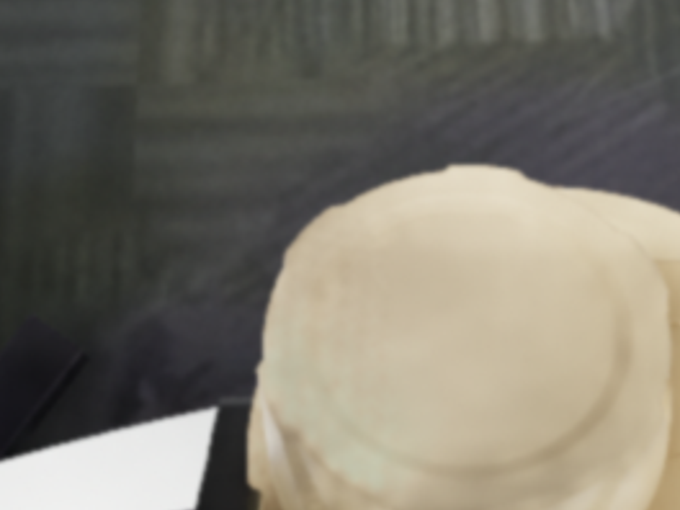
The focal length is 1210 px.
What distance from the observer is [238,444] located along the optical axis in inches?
5.66

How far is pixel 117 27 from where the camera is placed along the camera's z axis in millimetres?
1350

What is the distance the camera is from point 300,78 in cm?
131.9

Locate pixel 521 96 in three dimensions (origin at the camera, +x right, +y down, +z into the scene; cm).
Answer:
(19.6, -17.1, 130.0)

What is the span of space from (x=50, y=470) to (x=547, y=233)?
39.2 centimetres

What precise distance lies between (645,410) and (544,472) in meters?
0.011

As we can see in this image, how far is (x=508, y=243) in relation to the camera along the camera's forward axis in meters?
0.121

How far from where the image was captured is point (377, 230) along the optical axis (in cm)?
12.3

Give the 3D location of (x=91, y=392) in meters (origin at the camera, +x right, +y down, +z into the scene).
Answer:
(-0.252, 0.139, 1.225)

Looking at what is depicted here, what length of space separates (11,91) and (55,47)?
0.228 ft

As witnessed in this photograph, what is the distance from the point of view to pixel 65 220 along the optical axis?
1.283m

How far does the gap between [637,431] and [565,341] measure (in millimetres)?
11

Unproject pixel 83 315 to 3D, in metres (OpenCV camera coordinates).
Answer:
(-0.265, 0.063, 1.250)

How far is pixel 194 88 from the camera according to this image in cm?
132.2

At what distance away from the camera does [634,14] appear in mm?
1323

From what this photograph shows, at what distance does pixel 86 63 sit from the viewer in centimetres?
133.8

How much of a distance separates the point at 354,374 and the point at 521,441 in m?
0.017
